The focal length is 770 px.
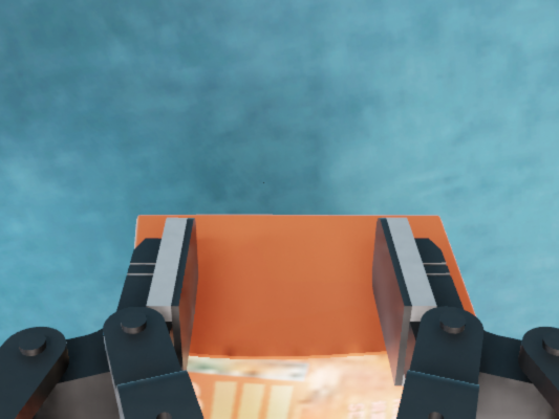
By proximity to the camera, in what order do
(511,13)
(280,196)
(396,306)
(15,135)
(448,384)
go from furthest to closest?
(280,196) → (15,135) → (511,13) → (396,306) → (448,384)

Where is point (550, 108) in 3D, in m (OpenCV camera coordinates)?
(0.099, -0.037, 0.284)

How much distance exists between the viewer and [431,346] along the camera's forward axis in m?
0.145

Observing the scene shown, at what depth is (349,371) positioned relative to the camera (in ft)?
0.607

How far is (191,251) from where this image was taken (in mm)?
179

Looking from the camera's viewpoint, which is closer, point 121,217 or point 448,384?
point 448,384

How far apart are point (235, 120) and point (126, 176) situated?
0.164 ft

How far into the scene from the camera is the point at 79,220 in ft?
1.022

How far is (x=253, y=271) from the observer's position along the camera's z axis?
0.657 ft

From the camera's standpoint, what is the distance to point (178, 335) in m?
0.159

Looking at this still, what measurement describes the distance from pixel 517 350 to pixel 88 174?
19.4 centimetres

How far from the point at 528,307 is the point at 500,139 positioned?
0.096m

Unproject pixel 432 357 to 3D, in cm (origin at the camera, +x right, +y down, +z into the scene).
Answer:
(2.8, 2.7, 14.2)

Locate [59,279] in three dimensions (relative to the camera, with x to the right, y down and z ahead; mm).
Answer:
(-96, 30, 332)

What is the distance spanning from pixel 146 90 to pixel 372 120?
0.083 m

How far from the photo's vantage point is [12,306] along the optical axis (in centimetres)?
34.2

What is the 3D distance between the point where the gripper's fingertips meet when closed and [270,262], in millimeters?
15

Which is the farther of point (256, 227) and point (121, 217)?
point (121, 217)

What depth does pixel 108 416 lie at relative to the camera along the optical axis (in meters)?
0.150

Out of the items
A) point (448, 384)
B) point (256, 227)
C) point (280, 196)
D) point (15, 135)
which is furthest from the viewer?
point (280, 196)

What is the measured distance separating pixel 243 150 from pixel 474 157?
0.088 m

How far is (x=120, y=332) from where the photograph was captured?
146 millimetres

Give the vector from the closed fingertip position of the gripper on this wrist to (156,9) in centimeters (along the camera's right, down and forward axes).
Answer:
(-4.3, -7.9, 6.6)

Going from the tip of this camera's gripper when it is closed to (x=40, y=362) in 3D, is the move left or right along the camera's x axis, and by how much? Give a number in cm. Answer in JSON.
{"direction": "left", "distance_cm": 4.5}

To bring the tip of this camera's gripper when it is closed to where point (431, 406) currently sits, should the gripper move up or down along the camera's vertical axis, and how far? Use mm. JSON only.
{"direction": "down", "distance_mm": 20}

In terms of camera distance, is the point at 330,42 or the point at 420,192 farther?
the point at 420,192
